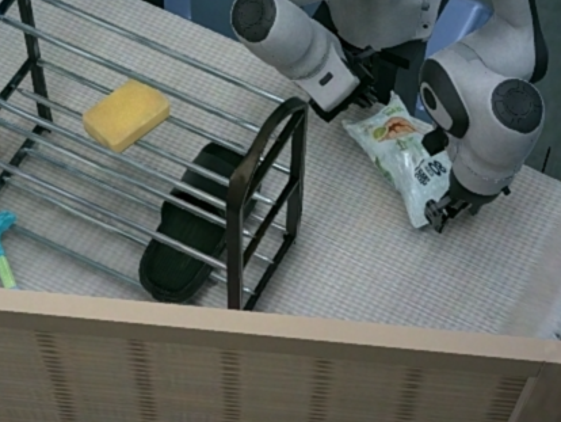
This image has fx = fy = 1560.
the shoe rack at pixel (239,189) camera depth:
1.85 m
the spot at (491,292) observed depth:
2.21 m
the spot at (297,394) camera range:
1.19 m
distance camera to the spot at (462,8):
3.04 m
the spot at (144,22) distance from lens:
2.44 m
depth of the spot at (447,79):
1.99 m
the spot at (183,267) z-depth:
2.16 m
the shoe rack at pixel (239,189) ↔ the spot at (183,267) distance:
0.34 m
